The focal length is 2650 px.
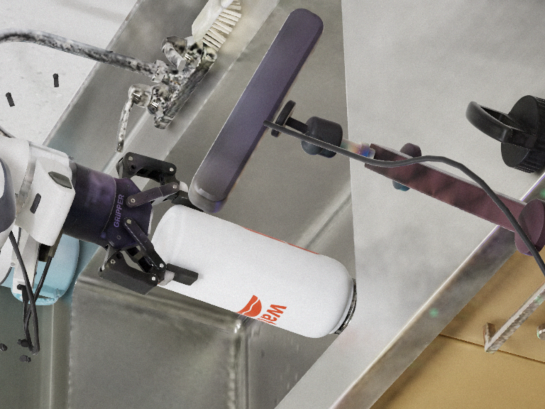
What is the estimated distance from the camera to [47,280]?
3.572 metres

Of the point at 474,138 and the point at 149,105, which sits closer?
the point at 474,138

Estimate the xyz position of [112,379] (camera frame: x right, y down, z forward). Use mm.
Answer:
(-213, 233, 3521)

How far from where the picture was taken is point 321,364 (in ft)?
9.016

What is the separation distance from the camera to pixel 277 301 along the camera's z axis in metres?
2.842

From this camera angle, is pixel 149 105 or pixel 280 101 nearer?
pixel 280 101

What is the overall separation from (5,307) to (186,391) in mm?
274

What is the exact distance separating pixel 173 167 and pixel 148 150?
0.606 metres

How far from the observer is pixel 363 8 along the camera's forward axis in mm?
2891

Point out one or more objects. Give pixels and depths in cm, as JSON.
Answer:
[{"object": "faucet", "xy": [166, 108], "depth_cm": 335.7}, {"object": "white dish brush", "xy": [210, 15], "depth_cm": 324.6}]

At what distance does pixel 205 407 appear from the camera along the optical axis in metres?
3.565

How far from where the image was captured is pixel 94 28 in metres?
3.352

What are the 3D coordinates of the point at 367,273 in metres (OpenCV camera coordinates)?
(0.097, 0.070, 2.699)

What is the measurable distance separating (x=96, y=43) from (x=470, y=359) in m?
0.886

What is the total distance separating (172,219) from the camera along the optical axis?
2.841 meters

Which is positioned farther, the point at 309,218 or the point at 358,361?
the point at 309,218

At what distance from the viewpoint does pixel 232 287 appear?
9.265 ft

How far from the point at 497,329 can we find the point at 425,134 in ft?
0.680
